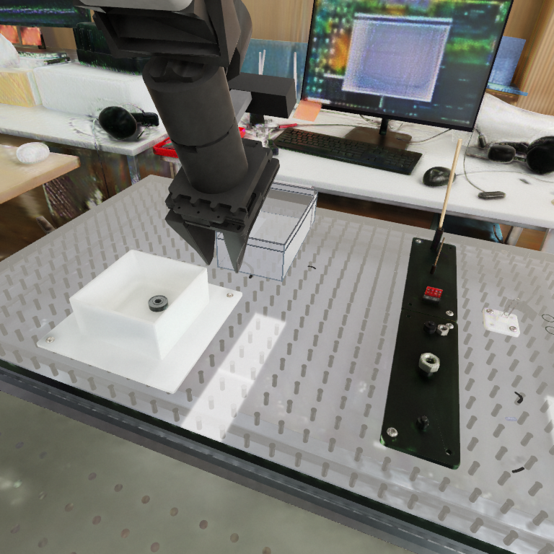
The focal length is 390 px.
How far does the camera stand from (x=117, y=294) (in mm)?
491

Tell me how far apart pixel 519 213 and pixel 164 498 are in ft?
3.081

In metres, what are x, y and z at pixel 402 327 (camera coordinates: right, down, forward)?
(0.153, 0.061, 0.481)

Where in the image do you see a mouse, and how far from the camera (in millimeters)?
(433,179), 999 millimeters

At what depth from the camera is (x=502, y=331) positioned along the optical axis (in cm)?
48.5

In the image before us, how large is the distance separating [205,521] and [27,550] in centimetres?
12.3

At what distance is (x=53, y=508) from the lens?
29.6 centimetres

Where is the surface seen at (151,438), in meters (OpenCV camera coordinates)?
(-0.130, 0.168, 0.409)

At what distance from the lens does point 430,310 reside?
509 millimetres

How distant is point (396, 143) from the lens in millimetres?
1246

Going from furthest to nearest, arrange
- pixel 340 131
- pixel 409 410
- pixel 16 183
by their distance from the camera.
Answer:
pixel 340 131, pixel 16 183, pixel 409 410

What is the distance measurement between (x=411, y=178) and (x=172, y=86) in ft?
2.960

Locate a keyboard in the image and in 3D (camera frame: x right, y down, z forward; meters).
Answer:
(394,159), at (0.335, -0.333, 1.115)

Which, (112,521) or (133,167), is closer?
(112,521)

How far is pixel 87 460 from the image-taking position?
1.071 ft

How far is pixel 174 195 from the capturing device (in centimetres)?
35.7

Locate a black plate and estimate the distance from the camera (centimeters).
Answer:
(425, 423), 36.6 centimeters

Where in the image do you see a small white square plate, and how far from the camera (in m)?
(502, 322), 0.496 m

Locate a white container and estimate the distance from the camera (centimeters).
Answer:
(199,309), 48.2 centimeters

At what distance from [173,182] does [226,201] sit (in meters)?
0.059

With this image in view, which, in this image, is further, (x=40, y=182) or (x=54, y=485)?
(x=40, y=182)

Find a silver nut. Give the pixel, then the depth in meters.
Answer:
(428, 368), 0.409 meters

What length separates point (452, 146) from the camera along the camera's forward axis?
129.5 cm
